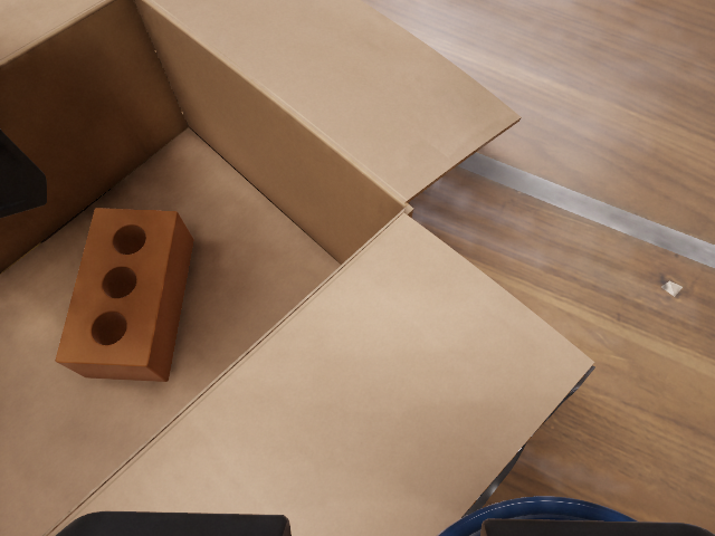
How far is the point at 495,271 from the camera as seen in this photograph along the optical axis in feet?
1.32

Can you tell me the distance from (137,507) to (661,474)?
294 mm

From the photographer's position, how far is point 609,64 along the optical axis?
47.4cm

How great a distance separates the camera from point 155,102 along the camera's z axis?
402 millimetres

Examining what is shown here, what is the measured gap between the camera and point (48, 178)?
14.84 inches

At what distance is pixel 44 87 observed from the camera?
33.3 centimetres

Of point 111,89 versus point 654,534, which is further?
point 111,89

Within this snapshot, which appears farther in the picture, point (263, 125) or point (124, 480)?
point (263, 125)

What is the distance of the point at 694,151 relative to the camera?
0.44m

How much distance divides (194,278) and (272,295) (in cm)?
5.4

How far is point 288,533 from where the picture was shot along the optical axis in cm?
5.1

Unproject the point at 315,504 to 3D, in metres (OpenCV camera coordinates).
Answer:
(-0.015, 0.083, 0.208)

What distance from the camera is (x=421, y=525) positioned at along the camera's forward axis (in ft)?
0.66

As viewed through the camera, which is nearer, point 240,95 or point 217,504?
point 217,504

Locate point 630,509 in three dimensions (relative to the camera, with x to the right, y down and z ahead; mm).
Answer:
(158, 140, 342)

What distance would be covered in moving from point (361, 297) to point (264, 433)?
6.7cm

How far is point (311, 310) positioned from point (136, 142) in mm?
239
